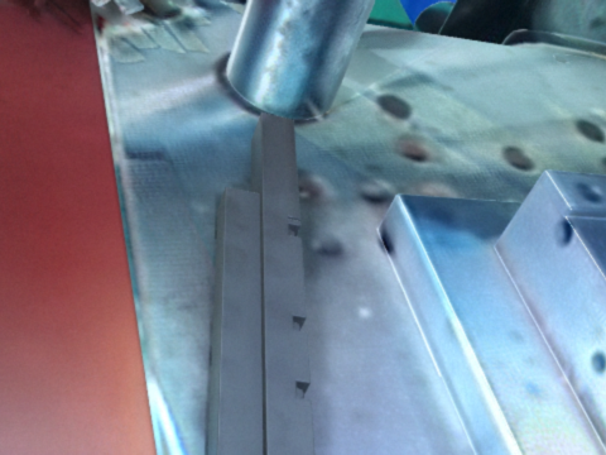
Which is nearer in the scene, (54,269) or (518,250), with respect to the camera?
(54,269)

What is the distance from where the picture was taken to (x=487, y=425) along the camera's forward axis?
219 mm

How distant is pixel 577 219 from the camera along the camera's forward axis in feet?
0.769

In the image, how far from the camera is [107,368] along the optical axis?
0.668 feet

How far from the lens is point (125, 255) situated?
231 millimetres

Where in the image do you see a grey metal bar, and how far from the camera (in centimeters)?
(260, 252), 23.6 centimeters

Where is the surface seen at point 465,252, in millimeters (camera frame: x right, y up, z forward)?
(50, -8, 258)

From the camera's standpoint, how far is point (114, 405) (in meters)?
0.197

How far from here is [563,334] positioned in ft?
0.762

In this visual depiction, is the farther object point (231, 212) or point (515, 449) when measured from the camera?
point (231, 212)

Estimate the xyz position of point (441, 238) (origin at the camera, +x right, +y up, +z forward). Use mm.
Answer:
(43, -3, 259)

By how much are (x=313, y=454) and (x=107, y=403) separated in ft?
0.160

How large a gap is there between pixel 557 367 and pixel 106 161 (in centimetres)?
14.4

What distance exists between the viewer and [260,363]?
0.208 meters

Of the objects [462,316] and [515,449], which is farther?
[462,316]

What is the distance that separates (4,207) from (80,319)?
4.2 centimetres

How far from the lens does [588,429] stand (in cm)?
22.0

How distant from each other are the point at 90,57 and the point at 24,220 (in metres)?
0.083
